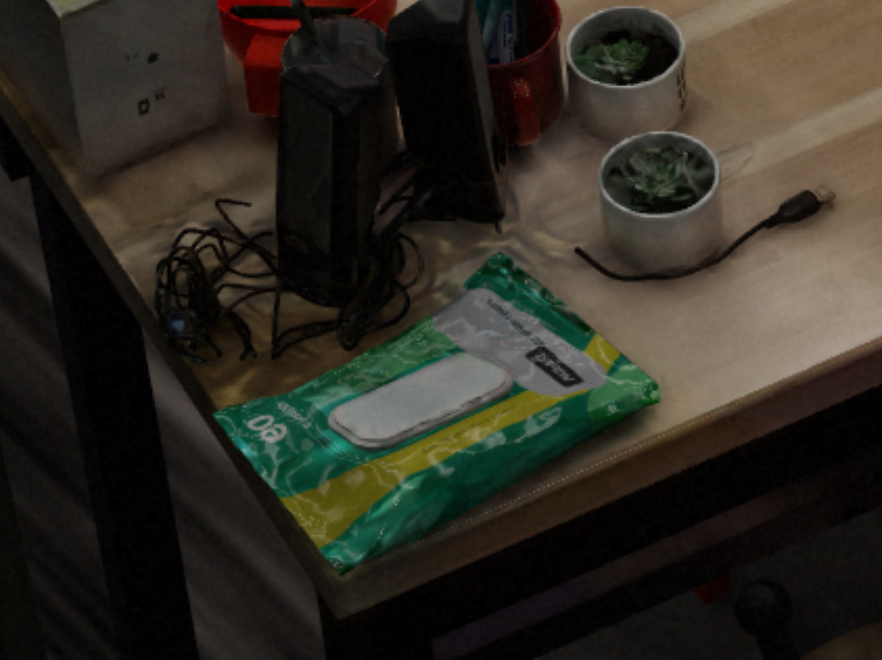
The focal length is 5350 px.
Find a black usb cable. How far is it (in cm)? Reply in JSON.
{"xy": [807, 205], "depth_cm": 351.8}
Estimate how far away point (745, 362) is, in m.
3.440
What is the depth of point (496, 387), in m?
3.396
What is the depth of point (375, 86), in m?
3.444
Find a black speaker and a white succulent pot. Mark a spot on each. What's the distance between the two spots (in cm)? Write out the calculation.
Black speaker: pixel (308, 251), depth ~ 349.4 cm
White succulent pot: pixel (659, 234), depth ~ 347.3 cm
Gap in the image plane ~ 22.8 cm
Depth gap = 349.4 - 347.3 = 2.1 cm
Distance = sqrt(gap in the image plane**2 + depth gap**2) = sqrt(22.8**2 + 2.1**2) = 22.9 cm
